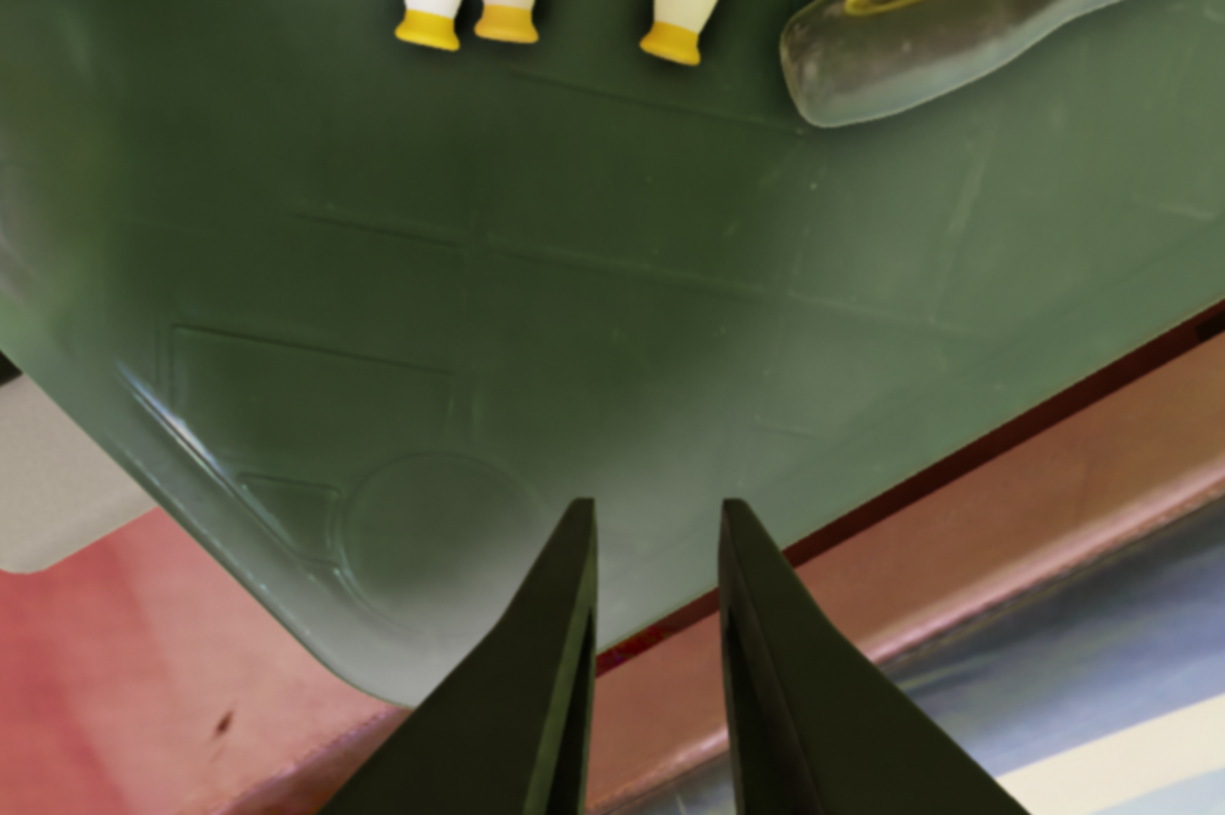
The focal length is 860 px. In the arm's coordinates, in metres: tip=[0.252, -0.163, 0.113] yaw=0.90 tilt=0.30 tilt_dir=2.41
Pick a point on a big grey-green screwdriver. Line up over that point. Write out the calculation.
Big grey-green screwdriver: pixel (902, 40)
Where the gripper would land: (643, 311)
Gap right in the image ≈ 0.055 m
Gap up in the image ≈ 0.068 m
Image right, in the arm's axes = (cos(yaw), sin(yaw)) = (cos(0.90), sin(0.90)) = (0.622, 0.783)
Image up, in the arm's axes = (-sin(yaw), cos(yaw)) = (-0.783, 0.622)
Move = gap right * image right + gap up * image up = 0.055 * (0.622, 0.783) + 0.068 * (-0.783, 0.622) = (-0.019, 0.085) m
Target = tip + move = (0.252, -0.163) + (-0.019, 0.085) = (0.233, -0.078) m
Distance to move = sqrt((-0.019)^2 + 0.085^2) = 0.087 m
Already lined up (within 0.02 m)? 0.087 >= 0.02, so no
